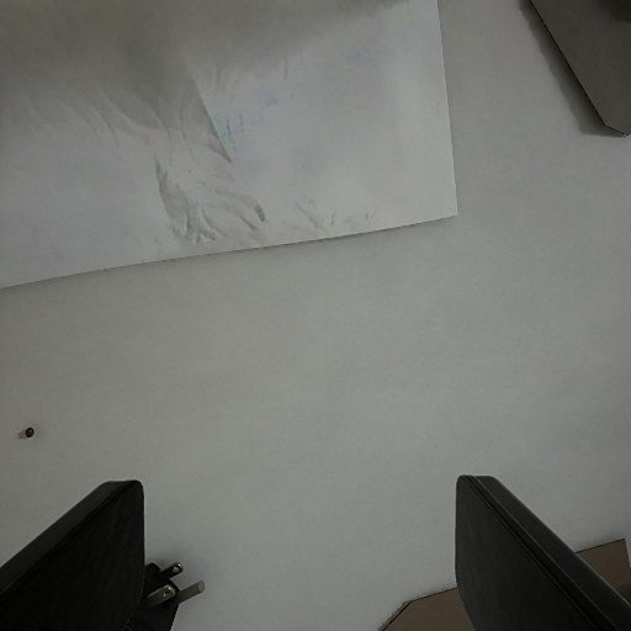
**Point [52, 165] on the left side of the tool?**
yes

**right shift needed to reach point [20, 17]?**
no

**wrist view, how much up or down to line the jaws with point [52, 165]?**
up 94 millimetres

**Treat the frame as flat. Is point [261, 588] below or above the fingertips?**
below

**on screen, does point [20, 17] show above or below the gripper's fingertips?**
above

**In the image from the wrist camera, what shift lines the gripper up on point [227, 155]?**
left 33 millimetres, up 101 millimetres

